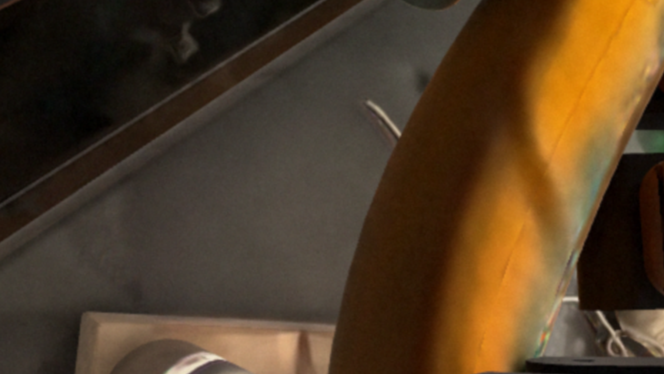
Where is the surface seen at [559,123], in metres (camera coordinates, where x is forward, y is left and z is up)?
(0.074, -0.022, 0.006)

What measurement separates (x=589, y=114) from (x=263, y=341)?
15.2 centimetres

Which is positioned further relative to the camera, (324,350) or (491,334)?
(324,350)

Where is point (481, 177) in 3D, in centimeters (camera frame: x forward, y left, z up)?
(7.3, -1.4, 0.1)

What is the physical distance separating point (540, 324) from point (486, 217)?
1.3 centimetres

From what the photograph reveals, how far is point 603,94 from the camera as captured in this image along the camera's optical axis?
0.250ft

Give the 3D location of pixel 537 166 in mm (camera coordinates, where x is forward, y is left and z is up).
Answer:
(74, -20, 2)

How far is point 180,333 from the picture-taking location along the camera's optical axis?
20.0cm

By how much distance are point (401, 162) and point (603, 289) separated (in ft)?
0.11

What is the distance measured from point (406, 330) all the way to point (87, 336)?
0.468 feet

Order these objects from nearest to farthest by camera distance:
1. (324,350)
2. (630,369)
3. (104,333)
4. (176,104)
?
(630,369)
(104,333)
(324,350)
(176,104)

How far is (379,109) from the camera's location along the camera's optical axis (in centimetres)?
24.6

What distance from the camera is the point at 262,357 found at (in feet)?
0.70

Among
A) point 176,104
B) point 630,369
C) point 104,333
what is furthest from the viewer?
point 176,104

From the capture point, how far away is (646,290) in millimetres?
92

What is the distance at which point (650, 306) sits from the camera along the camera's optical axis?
0.09 m

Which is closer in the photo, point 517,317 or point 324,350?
point 517,317

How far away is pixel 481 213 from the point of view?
0.07 m

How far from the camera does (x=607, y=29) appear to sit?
77 millimetres

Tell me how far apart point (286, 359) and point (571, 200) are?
0.500ft

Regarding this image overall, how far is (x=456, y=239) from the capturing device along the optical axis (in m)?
0.07

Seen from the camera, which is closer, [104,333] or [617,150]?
[617,150]
